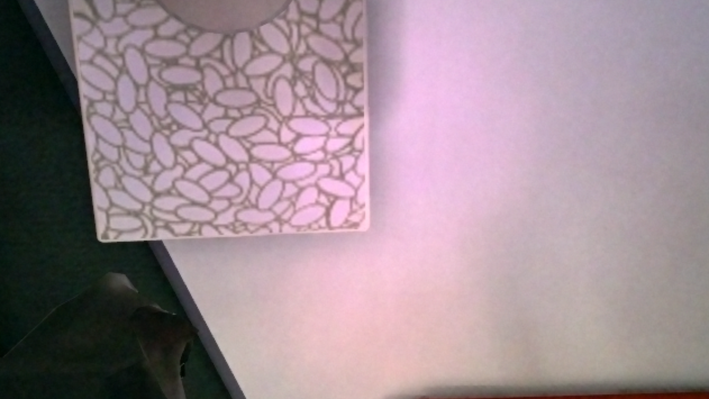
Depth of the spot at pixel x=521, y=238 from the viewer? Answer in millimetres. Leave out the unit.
155

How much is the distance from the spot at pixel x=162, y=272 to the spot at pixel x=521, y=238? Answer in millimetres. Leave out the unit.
57

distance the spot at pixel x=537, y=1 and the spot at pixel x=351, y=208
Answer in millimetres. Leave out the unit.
39

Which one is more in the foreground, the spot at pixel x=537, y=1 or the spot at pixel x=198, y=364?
spot at pixel x=537, y=1

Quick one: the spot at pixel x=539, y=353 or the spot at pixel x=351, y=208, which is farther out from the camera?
spot at pixel x=539, y=353

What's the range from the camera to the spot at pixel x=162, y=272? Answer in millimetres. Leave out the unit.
165

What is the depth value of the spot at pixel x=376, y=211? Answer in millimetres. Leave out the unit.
152

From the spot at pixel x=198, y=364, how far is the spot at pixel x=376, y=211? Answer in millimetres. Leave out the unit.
45

